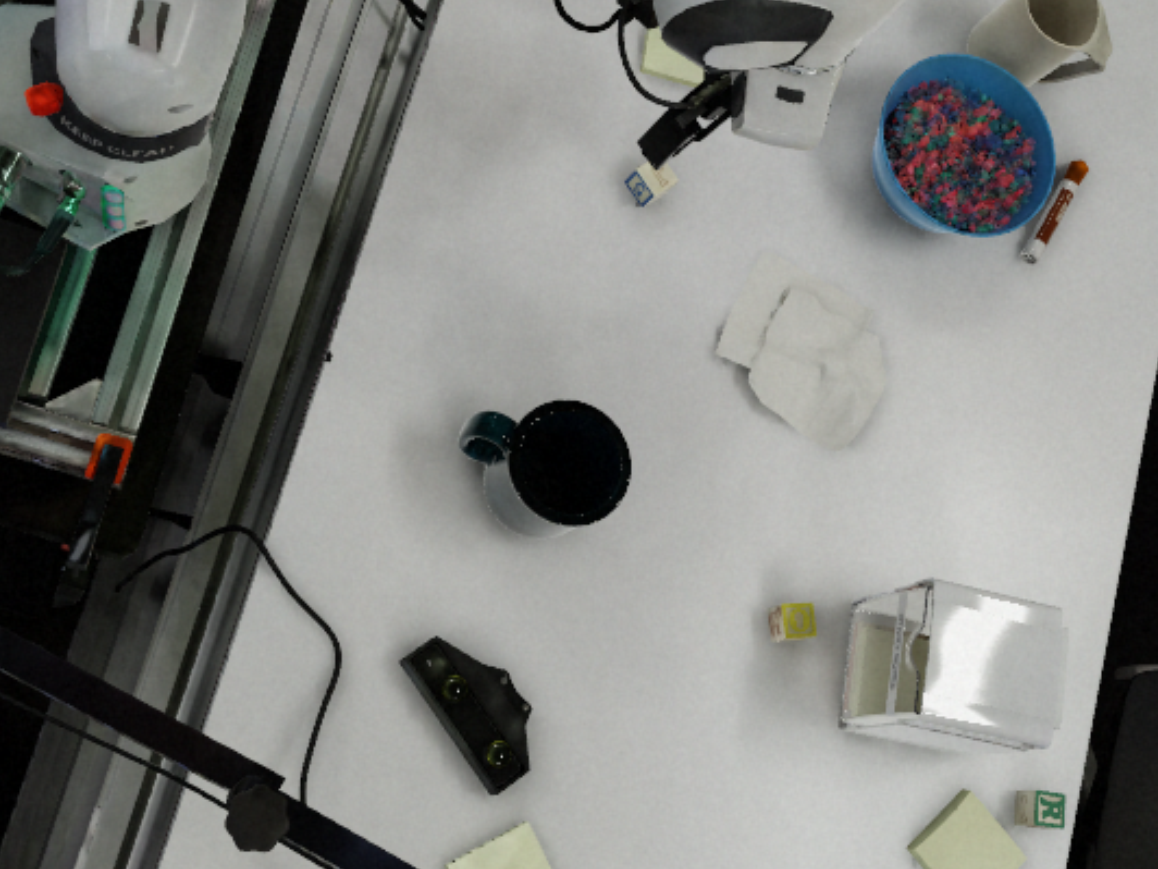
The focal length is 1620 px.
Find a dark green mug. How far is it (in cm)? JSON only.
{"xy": [536, 482], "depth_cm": 136.8}
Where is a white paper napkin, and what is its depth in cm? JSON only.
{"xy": [799, 384], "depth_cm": 144.8}
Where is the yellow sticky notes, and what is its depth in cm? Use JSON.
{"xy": [954, 837], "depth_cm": 138.7}
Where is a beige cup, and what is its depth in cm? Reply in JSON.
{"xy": [1021, 46], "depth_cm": 149.0}
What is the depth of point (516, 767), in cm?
131.0
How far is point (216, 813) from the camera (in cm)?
127.2
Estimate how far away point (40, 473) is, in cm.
128.0
